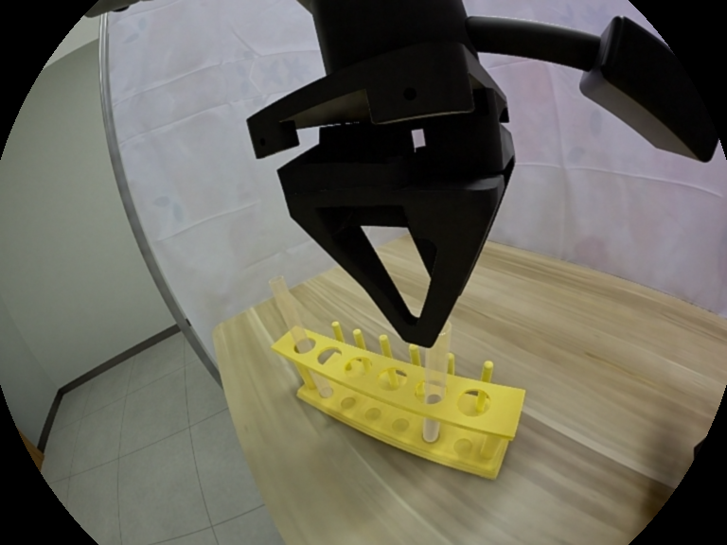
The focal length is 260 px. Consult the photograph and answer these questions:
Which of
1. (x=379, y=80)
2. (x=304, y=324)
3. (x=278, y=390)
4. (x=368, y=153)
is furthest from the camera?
(x=304, y=324)

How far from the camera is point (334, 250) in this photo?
0.298 ft

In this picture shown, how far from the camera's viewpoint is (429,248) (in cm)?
13.4

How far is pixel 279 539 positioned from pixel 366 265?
3.481 ft

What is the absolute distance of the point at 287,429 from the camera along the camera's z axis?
244 mm

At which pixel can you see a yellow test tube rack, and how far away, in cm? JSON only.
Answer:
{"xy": [491, 429], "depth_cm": 12.6}

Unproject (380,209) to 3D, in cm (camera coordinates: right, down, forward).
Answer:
(0.5, -1.8, 7.5)

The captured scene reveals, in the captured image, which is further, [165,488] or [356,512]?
[165,488]

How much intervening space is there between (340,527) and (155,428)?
1606 millimetres

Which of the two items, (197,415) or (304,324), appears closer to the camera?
(304,324)

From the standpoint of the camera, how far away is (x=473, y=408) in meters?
0.214

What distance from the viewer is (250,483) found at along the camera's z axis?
74.2cm

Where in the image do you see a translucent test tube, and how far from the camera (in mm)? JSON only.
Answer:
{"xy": [296, 329], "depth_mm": 228}

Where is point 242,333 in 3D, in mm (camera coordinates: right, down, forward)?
(-216, 109, 427)

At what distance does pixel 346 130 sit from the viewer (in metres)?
0.101

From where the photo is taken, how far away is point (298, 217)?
3.33 inches

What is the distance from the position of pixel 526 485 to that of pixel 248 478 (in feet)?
3.606

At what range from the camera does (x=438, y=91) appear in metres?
0.035

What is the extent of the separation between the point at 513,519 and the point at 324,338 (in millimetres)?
240
